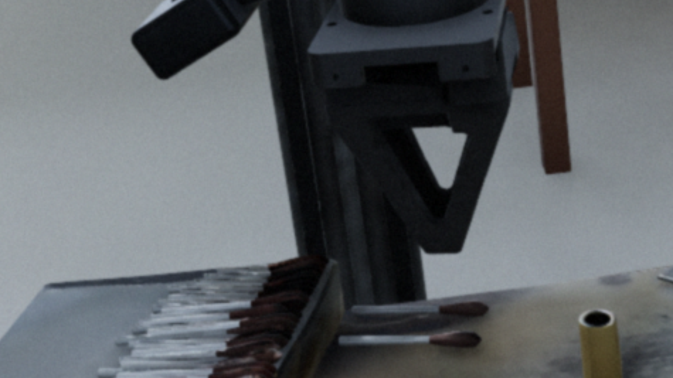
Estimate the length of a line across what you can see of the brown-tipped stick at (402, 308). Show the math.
Physical span ≈ 5.6 cm
Endpoints: (351, 308), (488, 308)
Apparent span = 488 − 351 = 137 px
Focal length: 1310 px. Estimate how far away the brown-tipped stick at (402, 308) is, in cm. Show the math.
Distance = focal length × physical span ÷ apparent span = 1310 × 5.6 ÷ 137 = 53.5 cm
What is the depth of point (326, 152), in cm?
106.1
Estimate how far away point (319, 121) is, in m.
1.05
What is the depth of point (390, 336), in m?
0.52
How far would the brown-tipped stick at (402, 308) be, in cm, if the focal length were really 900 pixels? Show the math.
Distance = focal length × physical span ÷ apparent span = 900 × 5.6 ÷ 137 = 36.8 cm
